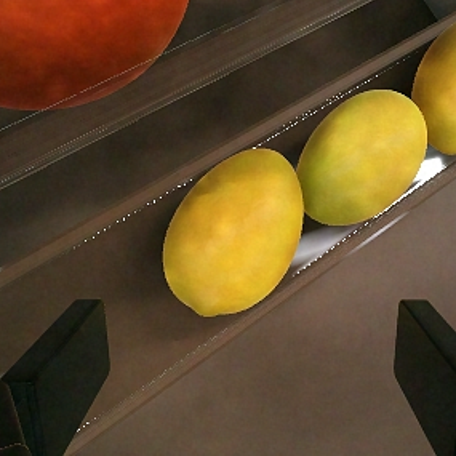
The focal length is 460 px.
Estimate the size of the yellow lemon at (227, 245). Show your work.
Physical size ≈ 7.4 cm
Opposite edges: (184, 303), (289, 163)
Size in the image = √((289 - 184)² + (303 - 163)²) = 175 px
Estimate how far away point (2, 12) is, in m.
0.082
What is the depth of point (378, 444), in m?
0.234
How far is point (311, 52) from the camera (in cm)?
26.8
